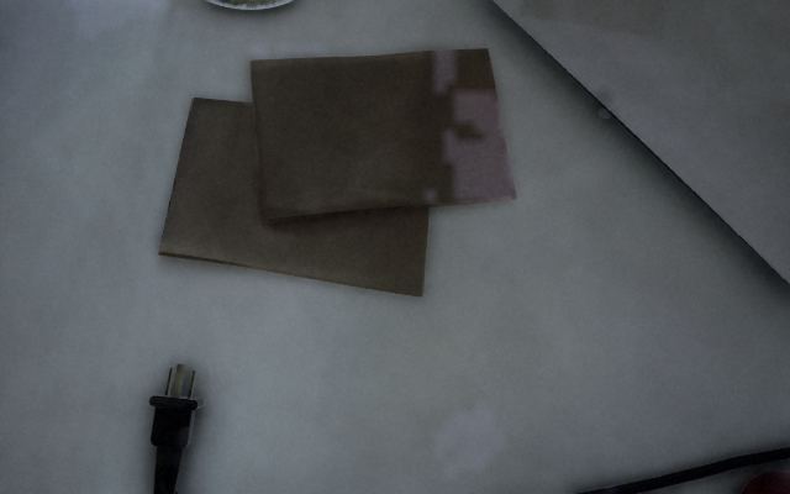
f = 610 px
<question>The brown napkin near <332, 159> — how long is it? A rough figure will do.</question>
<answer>Roughly 16 cm.</answer>
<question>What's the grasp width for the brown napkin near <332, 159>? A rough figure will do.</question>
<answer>roughly 11 cm</answer>
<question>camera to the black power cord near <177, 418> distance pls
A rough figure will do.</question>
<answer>35 cm from the camera.</answer>
